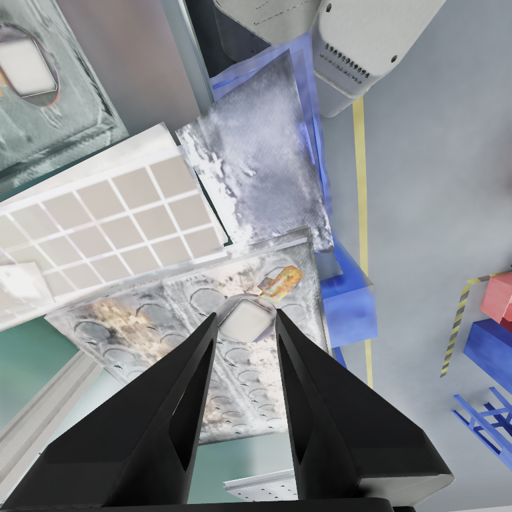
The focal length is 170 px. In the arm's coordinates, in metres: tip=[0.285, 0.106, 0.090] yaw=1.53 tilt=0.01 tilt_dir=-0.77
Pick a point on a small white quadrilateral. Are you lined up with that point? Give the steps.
Small white quadrilateral: pixel (17, 285)
Going straight down, the gripper lands at: (248, 266)
Offset right in the picture ≈ -0.231 m
Offset up in the picture ≈ -0.020 m
Picture right, in the arm's axes = (cos(yaw), sin(yaw)) = (cos(1.53), sin(1.53)) = (0.041, 0.999)
Picture up, in the arm's axes = (-sin(yaw), cos(yaw)) = (-0.999, 0.041)
Move = offset right × picture right + offset up × picture up = -0.231 × (0.041, 0.999) + (-0.020) × (-0.999, 0.041) = (0.011, -0.232) m
Target = tip + move = (0.285, 0.106) + (0.011, -0.232) = (0.296, -0.126) m
Distance to move = √(0.011² + (-0.232)²) = 0.232 m
Lined up (within 0.02 m)? 0.232 ≥ 0.02, so no
